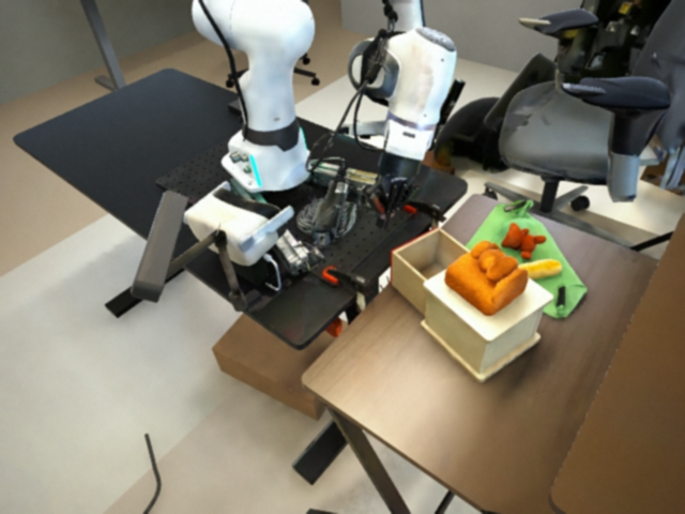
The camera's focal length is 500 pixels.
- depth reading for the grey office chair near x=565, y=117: 172 cm
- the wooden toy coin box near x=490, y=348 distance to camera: 78 cm
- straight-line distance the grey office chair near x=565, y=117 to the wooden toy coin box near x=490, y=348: 126 cm
